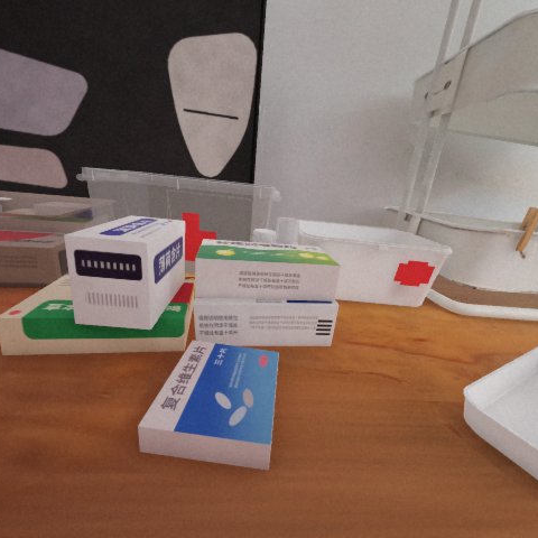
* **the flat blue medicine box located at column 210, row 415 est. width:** 7.8cm.
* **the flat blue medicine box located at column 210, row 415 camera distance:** 16.1cm.
